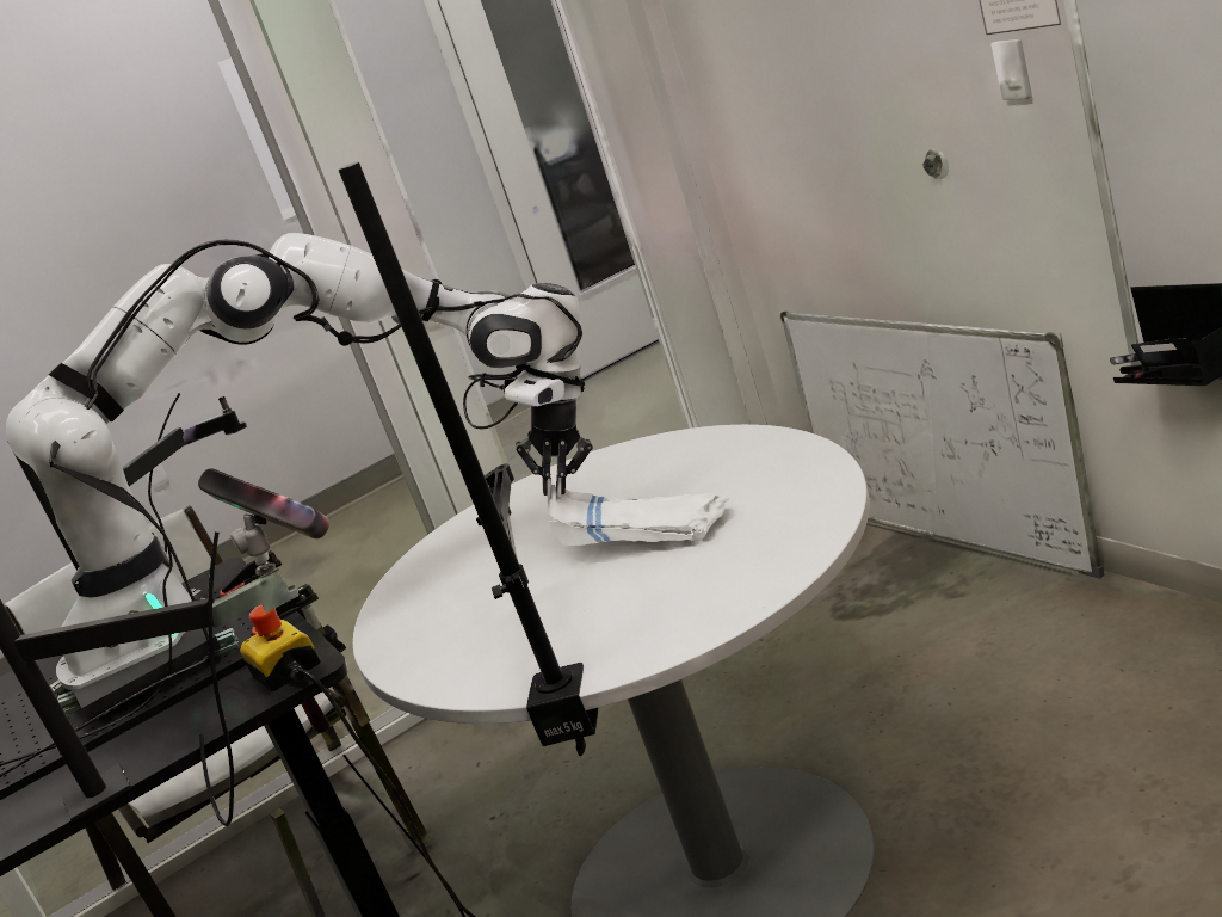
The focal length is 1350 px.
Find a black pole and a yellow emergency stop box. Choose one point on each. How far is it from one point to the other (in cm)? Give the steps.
Black pole: at (460, 441), depth ≈ 175.9 cm
Yellow emergency stop box: at (267, 665), depth ≈ 183.4 cm
Gap across the image ≈ 40.7 cm
Depth gap = 183.4 - 175.9 = 7.5 cm
Distance = √(gap across the image² + depth gap²) = √(40.7² + 7.5²) = 41.4 cm
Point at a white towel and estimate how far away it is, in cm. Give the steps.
Pixel: (579, 518)
Edges: (549, 515), (713, 522)
Size in pixels = √((713 - 549)² + (522 - 515)²) = 164 px
Real size ≈ 27.0 cm
Depth = focal length × real size / size in pixels = 1350 × 27.0 / 164 = 222.3 cm
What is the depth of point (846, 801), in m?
2.582
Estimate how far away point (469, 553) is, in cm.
243.4
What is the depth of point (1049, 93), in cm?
255.9
